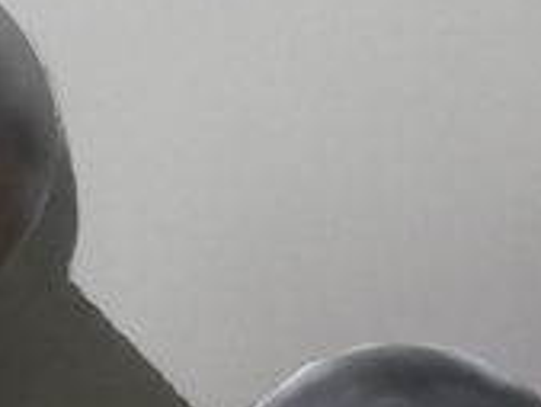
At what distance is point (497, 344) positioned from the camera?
0.209 m

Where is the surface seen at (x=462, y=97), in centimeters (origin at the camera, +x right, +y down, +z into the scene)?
(2.0, -1.1, 18.9)

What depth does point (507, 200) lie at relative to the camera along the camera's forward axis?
19.8 centimetres

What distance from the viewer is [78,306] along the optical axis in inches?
7.66

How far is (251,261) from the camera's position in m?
0.196

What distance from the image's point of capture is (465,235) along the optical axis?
199 mm

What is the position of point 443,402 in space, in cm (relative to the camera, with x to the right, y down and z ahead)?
(0.7, 0.8, 6.7)

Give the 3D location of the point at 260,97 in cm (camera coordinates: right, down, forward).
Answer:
(-0.1, -1.1, 18.4)

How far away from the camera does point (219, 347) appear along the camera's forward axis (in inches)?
7.93

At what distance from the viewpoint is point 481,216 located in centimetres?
19.8

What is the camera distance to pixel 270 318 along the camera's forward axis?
201 mm

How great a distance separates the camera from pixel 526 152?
194mm
